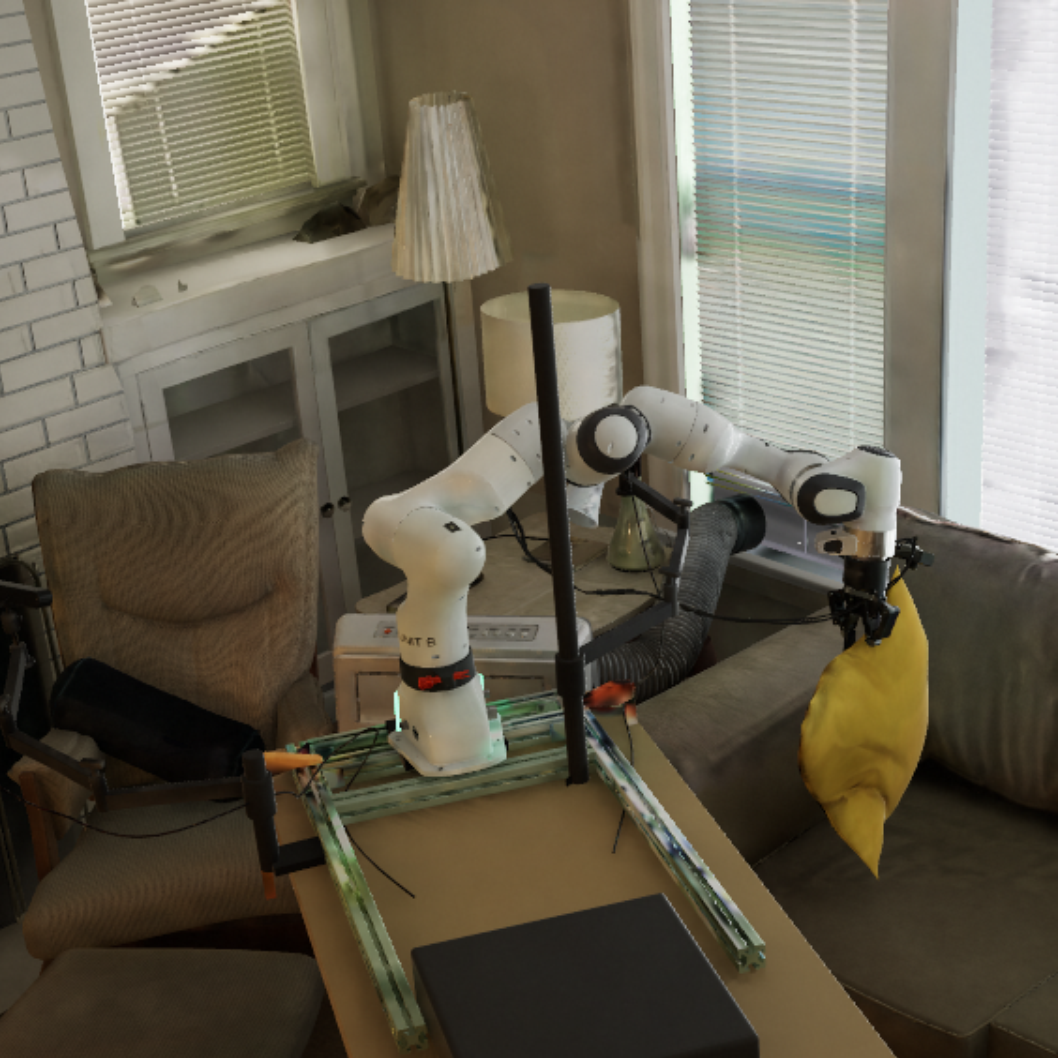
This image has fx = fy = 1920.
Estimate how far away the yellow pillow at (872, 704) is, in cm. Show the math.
True size ~ 41.6 cm
Edge pixels: (831, 823), (911, 597)
Size in the image = sqrt((911 - 831)**2 + (823 - 597)**2) = 240 px
Depth = focal length * true size / size in the image = 1920 * 41.6 / 240 = 332.8 cm
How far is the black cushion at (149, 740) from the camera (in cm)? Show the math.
True size ~ 15.8 cm
Edge pixels: (138, 766), (169, 694)
Size in the image = sqrt((169 - 138)**2 + (766 - 694)**2) = 78 px
Depth = focal length * true size / size in the image = 1920 * 15.8 / 78 = 388.9 cm
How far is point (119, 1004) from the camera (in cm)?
335.3
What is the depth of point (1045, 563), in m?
3.503
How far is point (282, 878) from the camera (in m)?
3.567
